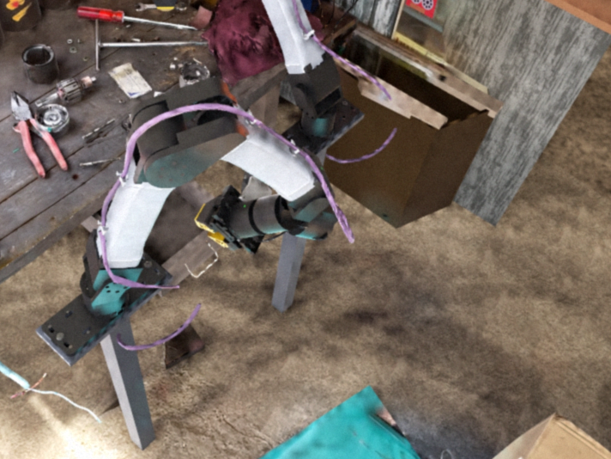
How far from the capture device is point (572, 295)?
2098mm

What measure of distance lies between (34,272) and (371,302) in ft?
3.128

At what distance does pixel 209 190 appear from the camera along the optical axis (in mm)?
2154

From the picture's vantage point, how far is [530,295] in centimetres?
208.1

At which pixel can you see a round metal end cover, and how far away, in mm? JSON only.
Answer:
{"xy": [54, 113], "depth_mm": 1264}

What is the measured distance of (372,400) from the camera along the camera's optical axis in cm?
177.7

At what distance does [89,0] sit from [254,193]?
2.205 feet

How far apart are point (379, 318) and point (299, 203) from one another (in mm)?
1064

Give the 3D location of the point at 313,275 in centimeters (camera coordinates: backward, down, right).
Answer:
(-203.1, 13.5, 2.4)

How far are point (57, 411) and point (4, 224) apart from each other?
74.9 cm

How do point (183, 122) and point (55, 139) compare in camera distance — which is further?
point (55, 139)

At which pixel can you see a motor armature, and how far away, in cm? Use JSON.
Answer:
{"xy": [67, 89], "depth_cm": 128.6}

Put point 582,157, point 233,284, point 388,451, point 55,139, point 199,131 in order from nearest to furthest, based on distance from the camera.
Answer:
1. point 199,131
2. point 55,139
3. point 388,451
4. point 233,284
5. point 582,157

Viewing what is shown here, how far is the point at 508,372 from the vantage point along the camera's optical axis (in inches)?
76.13

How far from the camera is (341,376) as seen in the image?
187.0 cm

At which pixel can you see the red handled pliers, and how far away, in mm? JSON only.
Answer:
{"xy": [22, 110], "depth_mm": 1275}

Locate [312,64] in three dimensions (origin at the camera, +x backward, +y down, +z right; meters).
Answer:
(-1.215, -0.290, 0.013)

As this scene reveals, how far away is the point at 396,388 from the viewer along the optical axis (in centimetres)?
187.1

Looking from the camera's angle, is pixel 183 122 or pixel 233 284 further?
pixel 233 284

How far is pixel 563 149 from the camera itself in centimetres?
242.3
